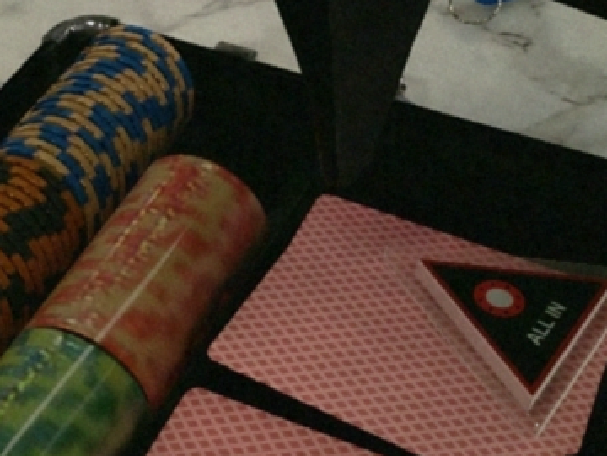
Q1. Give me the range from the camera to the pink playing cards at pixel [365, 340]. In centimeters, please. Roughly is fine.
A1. roughly 34cm

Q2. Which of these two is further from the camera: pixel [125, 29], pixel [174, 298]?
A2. pixel [125, 29]

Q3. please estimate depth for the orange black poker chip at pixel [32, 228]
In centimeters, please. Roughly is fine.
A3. roughly 35cm

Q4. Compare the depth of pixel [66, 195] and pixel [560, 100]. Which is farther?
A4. pixel [560, 100]

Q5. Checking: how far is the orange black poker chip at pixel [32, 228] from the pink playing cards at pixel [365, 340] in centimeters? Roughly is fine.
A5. roughly 9cm

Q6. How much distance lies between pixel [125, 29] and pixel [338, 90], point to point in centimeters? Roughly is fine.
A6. roughly 11cm

